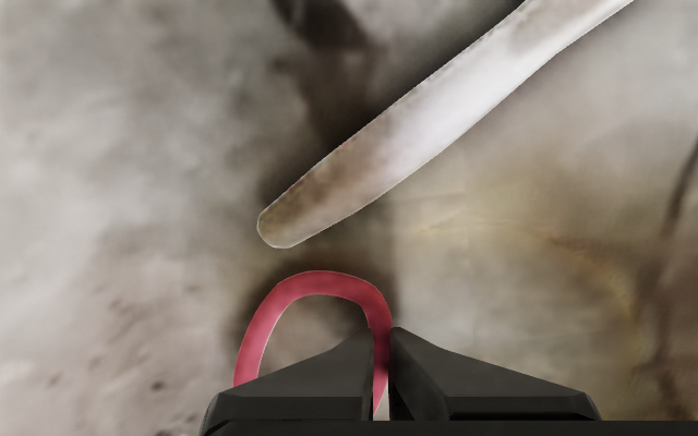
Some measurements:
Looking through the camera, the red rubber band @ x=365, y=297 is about 161 millimetres away.
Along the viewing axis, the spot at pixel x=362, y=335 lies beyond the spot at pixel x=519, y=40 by 32 millimetres.
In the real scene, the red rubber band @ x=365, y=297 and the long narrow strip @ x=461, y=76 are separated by 53 millimetres, point to point.
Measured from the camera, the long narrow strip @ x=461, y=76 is 130 millimetres away.
